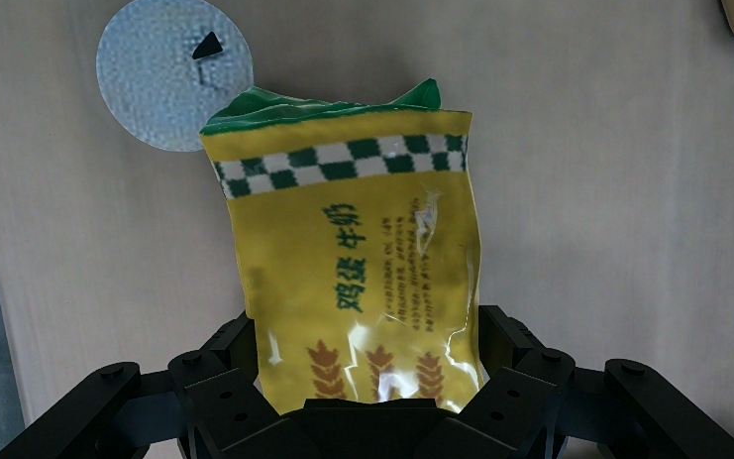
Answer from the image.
What's the distance from my viewpoint to the surface at [323, 286]?
Answer:
About 124 mm from the camera.
What's the distance from my viewpoint to the surface at [84, 98]?
Answer:
About 176 mm from the camera.
What's the distance from my viewpoint to the surface at [4, 26]?
Answer:
About 171 mm from the camera.
